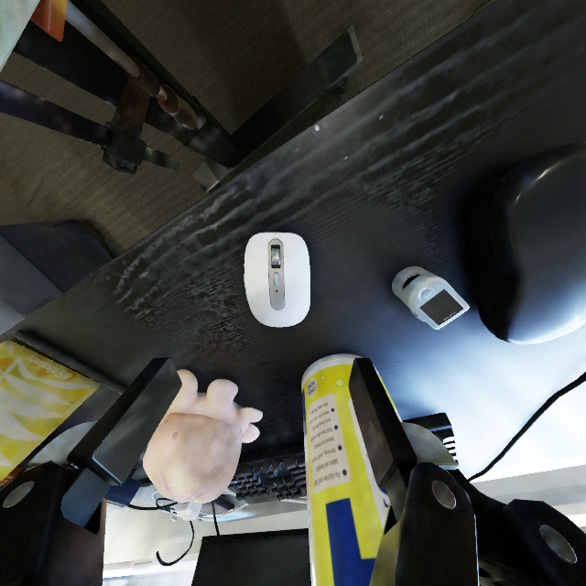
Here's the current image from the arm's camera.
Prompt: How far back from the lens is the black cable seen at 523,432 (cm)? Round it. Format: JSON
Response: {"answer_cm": 31}

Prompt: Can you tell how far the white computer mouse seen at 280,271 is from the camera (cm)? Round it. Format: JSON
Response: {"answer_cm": 15}

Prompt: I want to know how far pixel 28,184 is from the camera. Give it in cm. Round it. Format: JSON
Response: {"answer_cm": 77}

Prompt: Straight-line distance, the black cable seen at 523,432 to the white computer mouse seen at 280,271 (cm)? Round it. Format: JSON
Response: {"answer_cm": 53}

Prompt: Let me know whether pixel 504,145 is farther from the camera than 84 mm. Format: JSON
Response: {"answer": true}

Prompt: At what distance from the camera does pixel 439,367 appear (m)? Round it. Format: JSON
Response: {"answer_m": 0.24}

